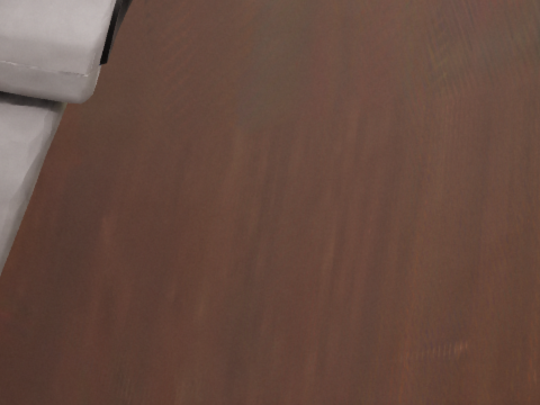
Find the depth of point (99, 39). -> 0.453 meters
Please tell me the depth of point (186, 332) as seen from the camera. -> 0.986 meters
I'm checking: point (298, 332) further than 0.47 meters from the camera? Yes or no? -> yes
